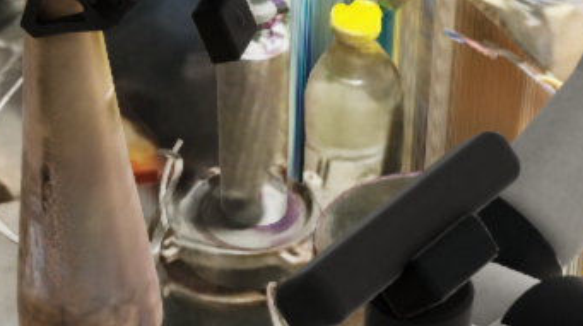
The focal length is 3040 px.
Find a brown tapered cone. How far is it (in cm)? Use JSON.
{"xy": [72, 316], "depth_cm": 215.7}
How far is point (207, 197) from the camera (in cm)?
241.2
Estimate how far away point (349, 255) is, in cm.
160.2
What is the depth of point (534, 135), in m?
1.943
